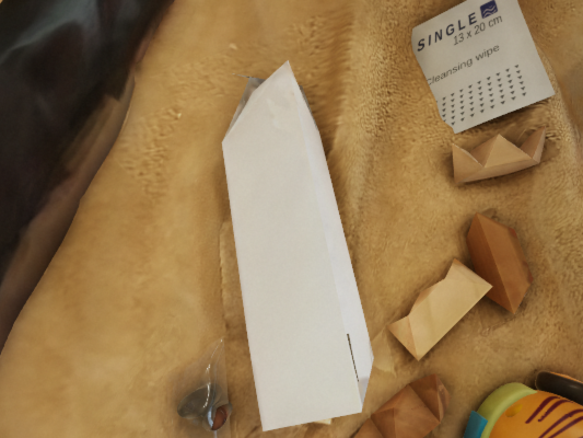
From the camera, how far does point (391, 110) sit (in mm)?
321

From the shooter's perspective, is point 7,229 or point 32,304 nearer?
point 7,229

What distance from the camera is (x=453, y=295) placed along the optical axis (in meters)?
0.280

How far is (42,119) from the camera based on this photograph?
290mm

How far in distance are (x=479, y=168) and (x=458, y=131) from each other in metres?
0.035

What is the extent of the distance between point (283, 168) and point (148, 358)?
0.504 feet

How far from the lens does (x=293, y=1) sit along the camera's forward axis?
1.099ft

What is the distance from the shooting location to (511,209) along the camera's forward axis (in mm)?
308

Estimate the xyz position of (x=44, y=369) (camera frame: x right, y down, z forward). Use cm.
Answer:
(-16.4, 10.0, 31.4)

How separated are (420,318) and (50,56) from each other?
271mm

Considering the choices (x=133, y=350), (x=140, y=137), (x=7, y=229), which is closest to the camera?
(x=7, y=229)

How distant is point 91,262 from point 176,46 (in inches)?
6.44

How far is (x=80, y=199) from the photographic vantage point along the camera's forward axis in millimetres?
327

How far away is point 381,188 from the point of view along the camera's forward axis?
316 mm

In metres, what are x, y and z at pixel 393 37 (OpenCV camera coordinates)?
(0.069, -0.123, 0.322)

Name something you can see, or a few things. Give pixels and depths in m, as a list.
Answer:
- long white package (275, 223): 0.260 m
- pale faceted block (410, 330): 0.282 m
- white sachet packet (455, 46): 0.315 m

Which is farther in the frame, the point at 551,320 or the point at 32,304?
the point at 32,304

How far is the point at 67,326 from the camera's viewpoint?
1.035 feet
